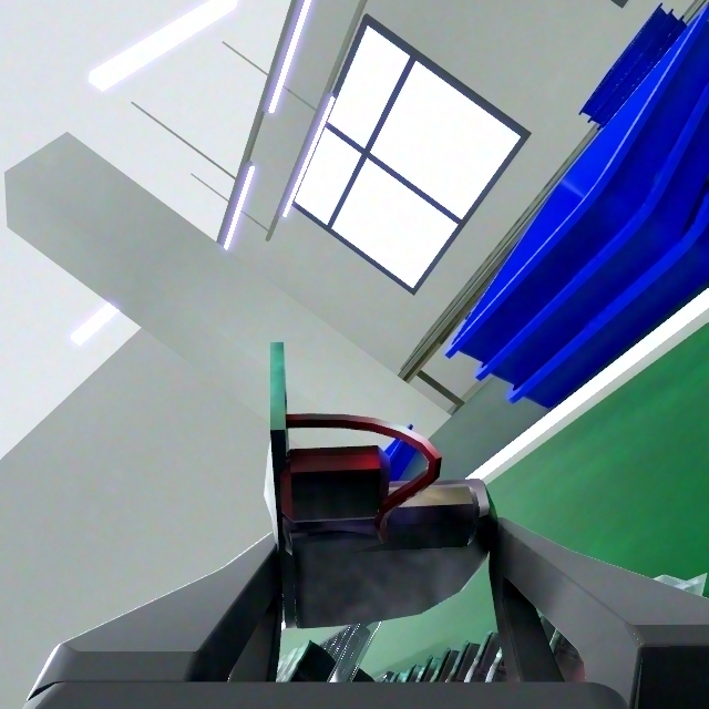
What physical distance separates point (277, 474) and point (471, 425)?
1.25m

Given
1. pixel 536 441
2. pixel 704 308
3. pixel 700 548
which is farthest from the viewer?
pixel 536 441

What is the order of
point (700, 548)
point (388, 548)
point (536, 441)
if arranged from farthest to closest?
point (536, 441)
point (700, 548)
point (388, 548)

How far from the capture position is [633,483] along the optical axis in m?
0.57

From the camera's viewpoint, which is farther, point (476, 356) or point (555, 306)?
point (476, 356)

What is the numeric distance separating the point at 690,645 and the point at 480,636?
1.963 feet

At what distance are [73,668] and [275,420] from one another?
4.8 cm

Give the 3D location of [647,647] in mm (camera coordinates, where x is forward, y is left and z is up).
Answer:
(89, -35, -35)

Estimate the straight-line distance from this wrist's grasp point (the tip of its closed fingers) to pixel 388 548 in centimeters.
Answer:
2.4

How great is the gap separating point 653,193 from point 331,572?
2.105ft

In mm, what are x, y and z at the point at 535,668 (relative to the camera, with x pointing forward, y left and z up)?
(144, -34, -59)

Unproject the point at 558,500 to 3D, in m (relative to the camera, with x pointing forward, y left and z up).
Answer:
(0.697, -0.188, -0.134)

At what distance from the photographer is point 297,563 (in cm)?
14.7

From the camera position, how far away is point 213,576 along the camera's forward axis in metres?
0.13

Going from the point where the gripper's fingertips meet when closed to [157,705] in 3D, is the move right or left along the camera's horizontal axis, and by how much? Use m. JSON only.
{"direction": "left", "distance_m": 0.030}

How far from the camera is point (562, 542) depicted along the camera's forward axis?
2.043 ft

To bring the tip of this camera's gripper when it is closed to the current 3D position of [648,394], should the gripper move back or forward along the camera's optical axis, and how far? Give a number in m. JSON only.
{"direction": "forward", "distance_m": 0.501}

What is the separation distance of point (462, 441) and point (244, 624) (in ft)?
4.04

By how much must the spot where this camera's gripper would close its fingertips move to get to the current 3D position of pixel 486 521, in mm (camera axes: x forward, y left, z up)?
(-17, -19, 10)

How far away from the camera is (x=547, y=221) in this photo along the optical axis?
3.727ft

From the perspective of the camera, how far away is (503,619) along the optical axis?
15.4cm

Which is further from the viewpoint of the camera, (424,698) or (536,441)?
(536,441)

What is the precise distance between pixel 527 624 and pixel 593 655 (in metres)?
0.05

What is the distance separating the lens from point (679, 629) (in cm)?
9.2

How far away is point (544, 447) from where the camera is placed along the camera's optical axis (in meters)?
0.86

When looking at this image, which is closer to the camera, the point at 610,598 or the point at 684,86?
the point at 610,598

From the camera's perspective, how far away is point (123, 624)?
10.3 cm
